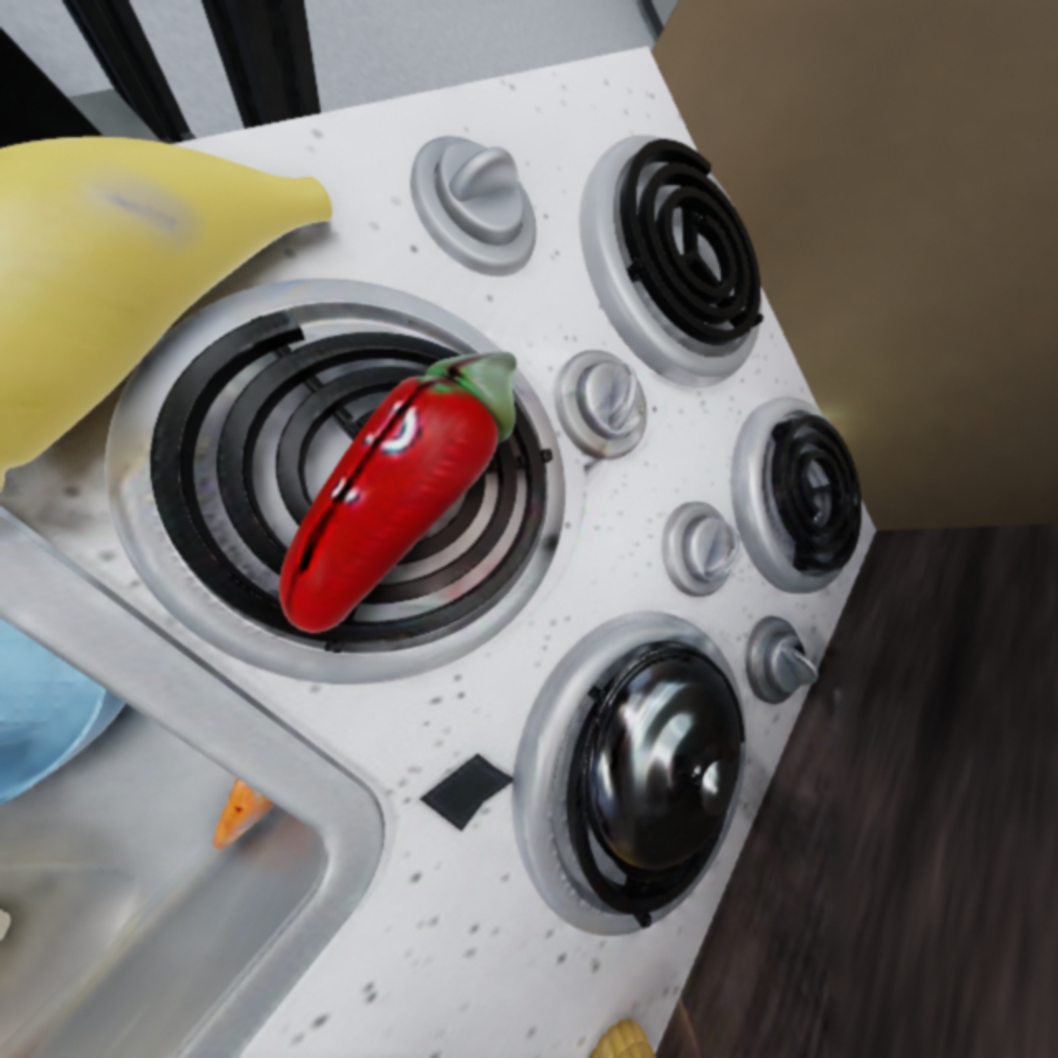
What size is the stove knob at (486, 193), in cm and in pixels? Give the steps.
Physical size ≈ 3.6 cm
Edge pixels: (434, 183), (523, 201)
Apparent size = √((523 - 434)² + (201 - 183)²) = 91 px
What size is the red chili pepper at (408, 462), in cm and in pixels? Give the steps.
Physical size ≈ 8.7 cm
Edge pixels: (279, 600), (511, 353)
Apparent size = √((511 - 279)² + (600 - 353)²) = 339 px
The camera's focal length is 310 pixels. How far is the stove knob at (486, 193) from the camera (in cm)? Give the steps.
Depth = focal length · physical size / apparent size = 310 · 3.6 / 91 = 12.3 cm
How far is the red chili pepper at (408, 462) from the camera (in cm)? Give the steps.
Depth = focal length · physical size / apparent size = 310 · 8.7 / 339 = 8.0 cm
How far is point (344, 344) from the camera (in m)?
0.094
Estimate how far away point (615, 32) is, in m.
0.972
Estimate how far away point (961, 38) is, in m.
0.132
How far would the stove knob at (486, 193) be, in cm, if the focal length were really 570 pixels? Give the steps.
Depth = focal length · physical size / apparent size = 570 · 3.6 / 91 = 22.5 cm
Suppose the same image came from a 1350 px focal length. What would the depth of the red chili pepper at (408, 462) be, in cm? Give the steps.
Depth = focal length · physical size / apparent size = 1350 · 8.7 / 339 = 34.6 cm
